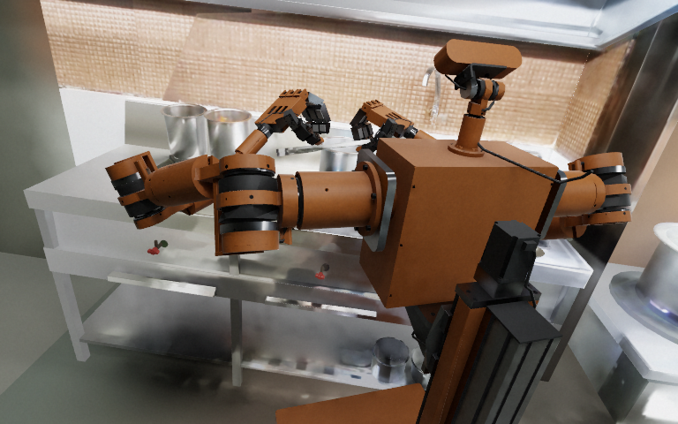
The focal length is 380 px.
Is the camera more than 110 cm away from the steel pot located at (183, 118)? (Y/N)
=> Y
Work out how far the spot at (538, 228) is from the camera's viewpoint. Use centimeters. Roughly is fine. Just the number.
=> 77
I'd like the distance from the camera to the long metal bar located at (334, 309). Use centimeters. Roughly is fine. Just the number.
=> 147
Roughly how far is the spot at (387, 276) from the long metal bar located at (334, 309) in the actual scene? Use centimeters. Roughly is fine. Just the number.
=> 80
Please estimate how far the spot at (440, 364) lies from the wall tap spout located at (425, 78). Use centimeters. Roughly is fine. Just the number.
=> 123
Report the depth value at the steel vessel located at (381, 366). Use centimeters. Roughly is fine. Just the number.
=> 165
